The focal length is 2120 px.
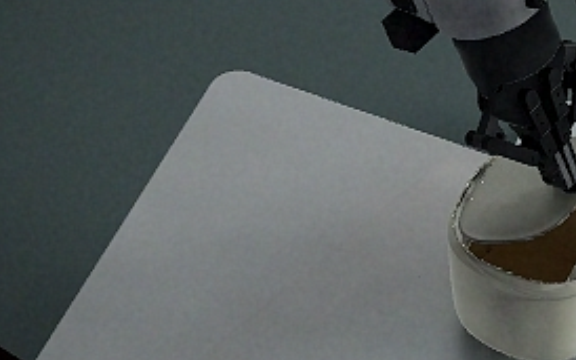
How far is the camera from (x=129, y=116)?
2.955m

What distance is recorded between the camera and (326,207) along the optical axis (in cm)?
186.2

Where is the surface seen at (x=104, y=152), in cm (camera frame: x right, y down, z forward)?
(-25.2, -3.7, 292.2)

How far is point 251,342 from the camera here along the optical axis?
70.30 inches

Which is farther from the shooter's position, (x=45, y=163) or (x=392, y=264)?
(x=45, y=163)

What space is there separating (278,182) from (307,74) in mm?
1108

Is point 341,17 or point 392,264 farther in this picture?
point 341,17

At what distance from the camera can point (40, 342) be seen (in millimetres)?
2748

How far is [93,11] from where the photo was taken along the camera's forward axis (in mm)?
3073

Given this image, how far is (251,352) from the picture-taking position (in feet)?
5.839

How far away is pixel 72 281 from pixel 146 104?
303mm

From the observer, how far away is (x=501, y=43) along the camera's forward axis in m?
1.512

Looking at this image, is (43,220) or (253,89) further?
(43,220)

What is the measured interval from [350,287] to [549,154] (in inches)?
11.10

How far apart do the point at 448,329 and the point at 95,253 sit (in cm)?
111.4

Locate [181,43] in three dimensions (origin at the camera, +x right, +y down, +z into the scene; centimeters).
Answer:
(-15.1, -19.4, 302.8)

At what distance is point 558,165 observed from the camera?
1608 millimetres

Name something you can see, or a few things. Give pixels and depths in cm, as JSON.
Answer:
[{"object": "cream trash bin", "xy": [524, 232], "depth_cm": 162.2}]
